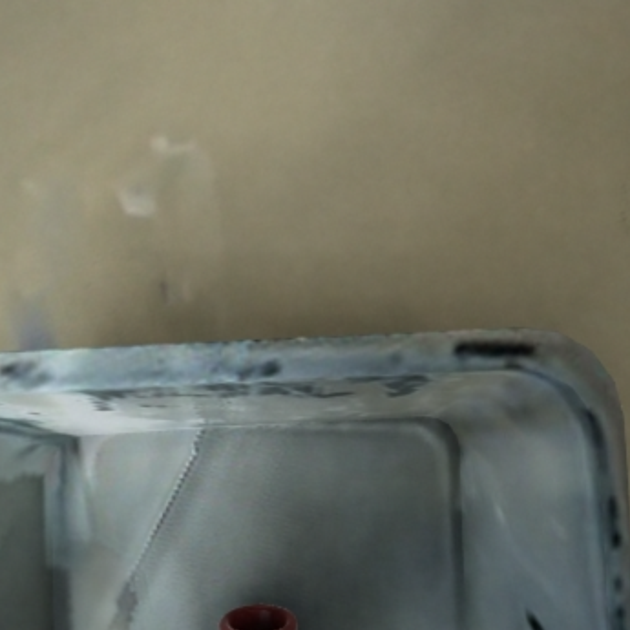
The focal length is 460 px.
**Question:** Estimate how far from the lens the point at 46,581 is.
**Answer:** approx. 10.6 centimeters

**Question:** What distance separates the point at 260,629 from the camera?
**Answer:** approx. 10.0 centimeters

**Question:** Can you tell how far the point at 329,411 is from the camera?
**Answer:** approx. 10.7 centimeters

**Question:** Identify the one closer to the camera: the point at 541,609 or the point at 397,468.
**Answer:** the point at 541,609

**Question:** Now find how far the point at 322,424 is from the point at 46,581.
**Answer:** approx. 8.1 centimeters

